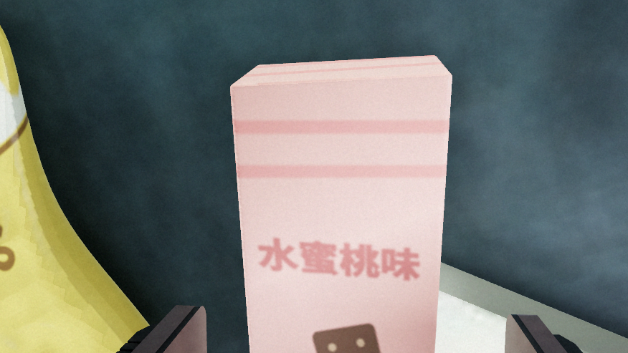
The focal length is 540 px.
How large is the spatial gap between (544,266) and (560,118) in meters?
0.05

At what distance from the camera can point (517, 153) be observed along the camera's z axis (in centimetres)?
17.8

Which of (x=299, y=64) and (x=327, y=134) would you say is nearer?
(x=327, y=134)

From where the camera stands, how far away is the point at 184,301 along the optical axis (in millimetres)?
236

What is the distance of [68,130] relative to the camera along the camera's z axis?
0.744 ft

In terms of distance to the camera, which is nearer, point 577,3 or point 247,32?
point 577,3

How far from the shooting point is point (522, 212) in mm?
183

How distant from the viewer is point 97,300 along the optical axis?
0.22m

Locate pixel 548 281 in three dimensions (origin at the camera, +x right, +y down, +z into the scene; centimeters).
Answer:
(8.3, 3.7, 18.8)

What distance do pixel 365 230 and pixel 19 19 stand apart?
168 millimetres

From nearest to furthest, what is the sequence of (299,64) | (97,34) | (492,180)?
1. (299,64)
2. (492,180)
3. (97,34)

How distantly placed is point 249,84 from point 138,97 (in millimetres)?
100

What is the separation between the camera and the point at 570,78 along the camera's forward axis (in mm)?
167

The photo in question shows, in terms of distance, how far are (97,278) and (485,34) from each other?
6.78 inches

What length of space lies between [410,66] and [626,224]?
100 mm

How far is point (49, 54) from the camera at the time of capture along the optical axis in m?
0.22

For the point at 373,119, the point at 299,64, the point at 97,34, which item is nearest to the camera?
the point at 373,119

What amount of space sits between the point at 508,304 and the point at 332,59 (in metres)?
0.10

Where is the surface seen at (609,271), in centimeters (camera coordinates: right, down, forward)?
(10.2, 3.3, 18.0)

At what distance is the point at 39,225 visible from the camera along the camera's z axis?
0.690 ft

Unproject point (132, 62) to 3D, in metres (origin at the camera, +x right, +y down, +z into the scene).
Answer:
(-0.068, -0.043, 0.210)

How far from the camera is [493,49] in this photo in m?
0.17

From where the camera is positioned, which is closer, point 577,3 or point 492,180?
point 577,3
